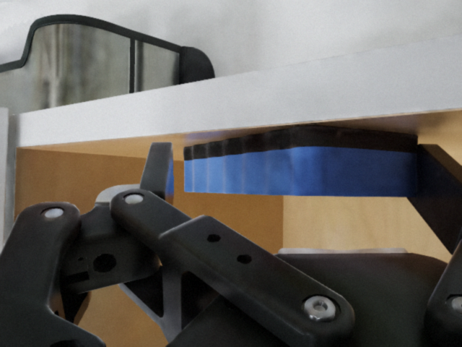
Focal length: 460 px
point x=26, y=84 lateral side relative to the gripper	Left.
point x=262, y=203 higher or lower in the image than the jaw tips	Lower.
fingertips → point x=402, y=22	316 millimetres.
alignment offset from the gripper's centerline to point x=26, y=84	Left by 212 millimetres and down by 57 millimetres.
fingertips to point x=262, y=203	266 millimetres.
